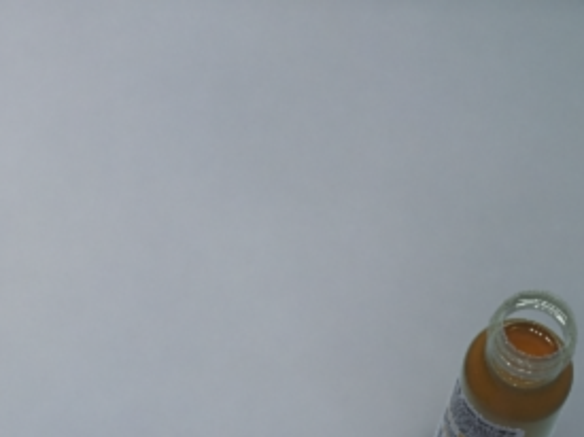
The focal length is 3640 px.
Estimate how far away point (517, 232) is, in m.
1.894
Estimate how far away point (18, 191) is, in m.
1.891
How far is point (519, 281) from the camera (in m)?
1.883
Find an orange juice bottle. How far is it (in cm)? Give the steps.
Location: (536, 336)
Edge pixels: (454, 378), (555, 423)
Size in pixels = sqrt((555 - 454)^2 + (423 - 378)^2) = 111 px
Physical size: about 5.2 cm
Distance = focal length * physical size / size in pixels = 3640 * 5.2 / 111 = 170.5 cm
